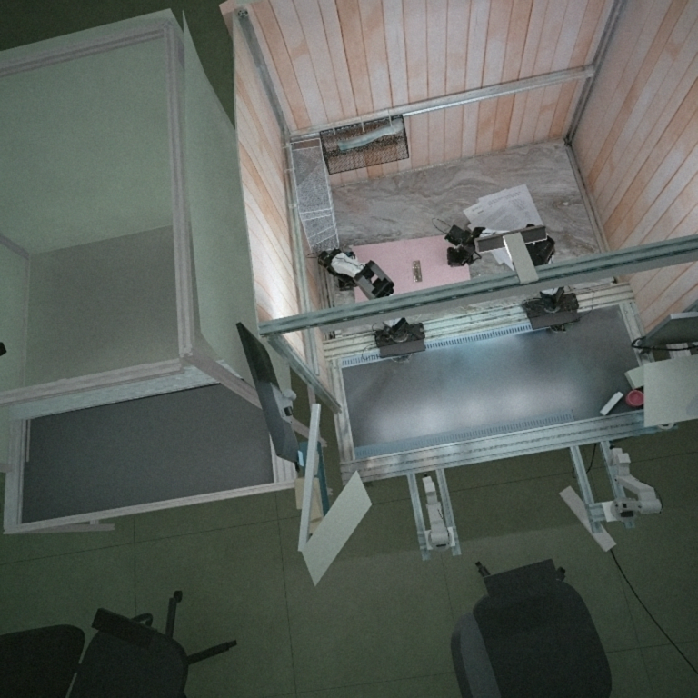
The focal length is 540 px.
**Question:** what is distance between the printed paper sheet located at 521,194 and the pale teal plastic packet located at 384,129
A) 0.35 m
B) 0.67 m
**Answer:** B

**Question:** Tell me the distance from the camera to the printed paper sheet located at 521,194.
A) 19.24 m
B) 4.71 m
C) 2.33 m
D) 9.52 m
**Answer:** C

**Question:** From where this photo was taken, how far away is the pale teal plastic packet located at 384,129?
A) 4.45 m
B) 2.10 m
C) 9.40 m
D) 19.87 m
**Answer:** B

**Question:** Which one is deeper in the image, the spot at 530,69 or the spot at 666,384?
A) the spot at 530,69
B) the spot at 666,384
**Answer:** A

